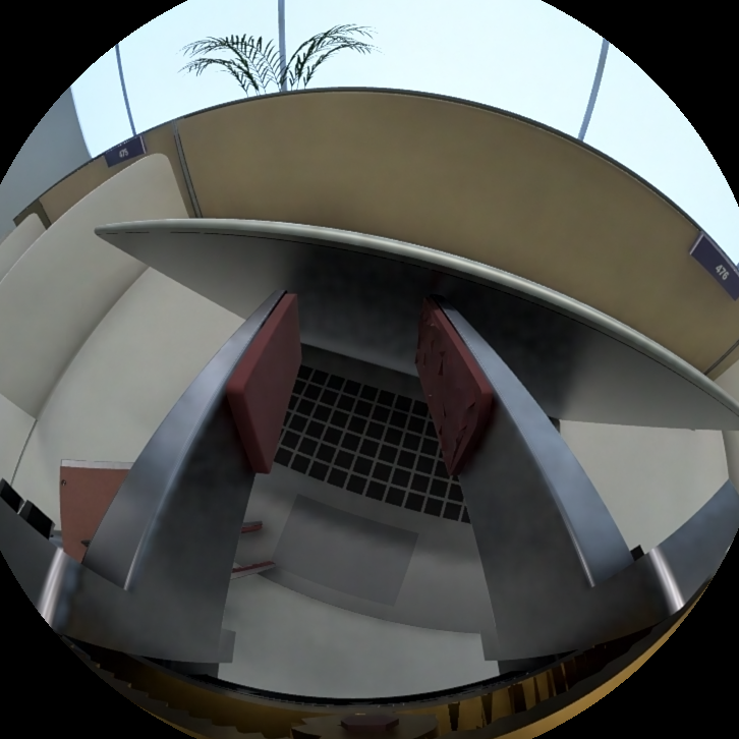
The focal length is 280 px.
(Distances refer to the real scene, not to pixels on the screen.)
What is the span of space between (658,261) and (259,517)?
0.707 metres

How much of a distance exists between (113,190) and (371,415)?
1.908ft

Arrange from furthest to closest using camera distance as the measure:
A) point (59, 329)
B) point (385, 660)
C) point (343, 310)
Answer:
point (59, 329)
point (385, 660)
point (343, 310)

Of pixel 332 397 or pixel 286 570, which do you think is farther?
pixel 332 397

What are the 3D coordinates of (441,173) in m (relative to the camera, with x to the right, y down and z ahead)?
(0.112, -0.302, 0.351)

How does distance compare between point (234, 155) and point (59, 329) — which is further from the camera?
point (234, 155)

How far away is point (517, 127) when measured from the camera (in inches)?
9.76

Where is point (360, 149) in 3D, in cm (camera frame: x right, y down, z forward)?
(-1.2, -34.9, 35.0)

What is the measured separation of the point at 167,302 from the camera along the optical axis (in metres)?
0.375

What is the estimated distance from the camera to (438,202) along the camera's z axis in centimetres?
39.4

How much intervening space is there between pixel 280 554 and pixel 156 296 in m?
0.455

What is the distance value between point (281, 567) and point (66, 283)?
21.10 inches

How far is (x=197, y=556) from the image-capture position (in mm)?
24

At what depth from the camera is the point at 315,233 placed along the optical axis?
2.41 inches

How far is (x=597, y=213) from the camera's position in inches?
11.55

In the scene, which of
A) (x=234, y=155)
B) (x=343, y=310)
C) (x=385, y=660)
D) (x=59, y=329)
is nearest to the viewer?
(x=343, y=310)

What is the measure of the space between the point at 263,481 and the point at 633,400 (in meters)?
0.284

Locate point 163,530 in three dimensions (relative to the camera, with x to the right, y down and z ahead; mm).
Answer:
(-20, 16, 19)

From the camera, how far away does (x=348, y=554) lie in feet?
0.677

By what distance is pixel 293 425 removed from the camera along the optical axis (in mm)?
266

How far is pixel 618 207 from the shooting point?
10.42 inches

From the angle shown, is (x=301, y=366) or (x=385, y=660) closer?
(x=385, y=660)

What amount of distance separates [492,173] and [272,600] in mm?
590
